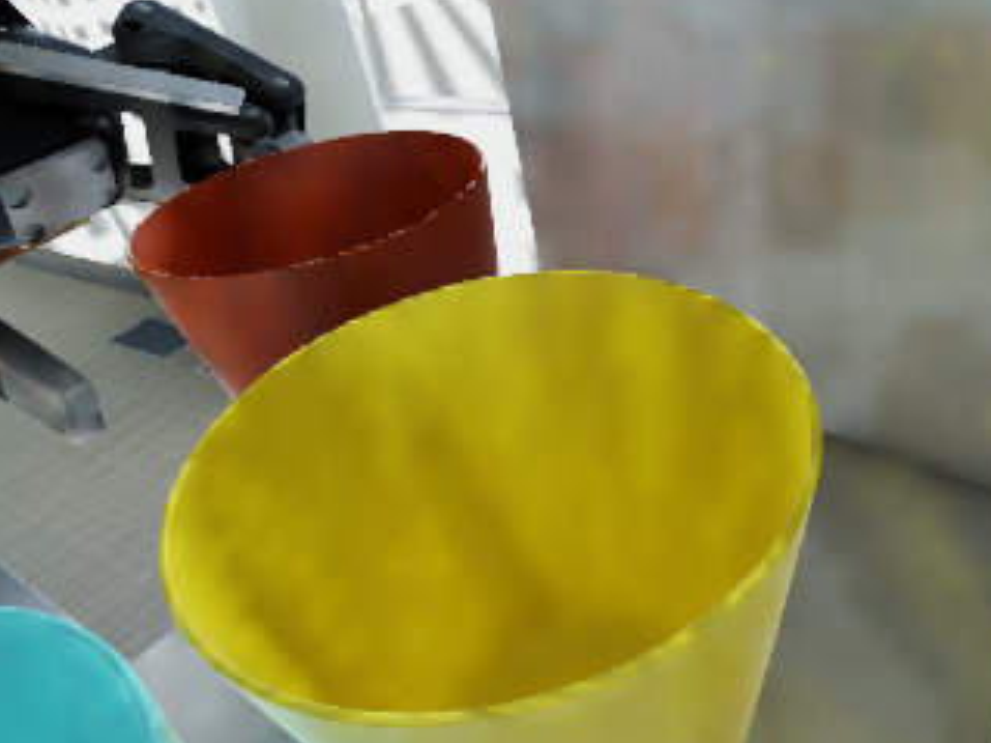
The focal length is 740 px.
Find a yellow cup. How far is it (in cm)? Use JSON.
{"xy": [585, 685], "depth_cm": 6.1}
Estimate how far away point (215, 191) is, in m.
0.18
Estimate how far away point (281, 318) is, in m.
0.14
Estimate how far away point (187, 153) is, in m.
0.23
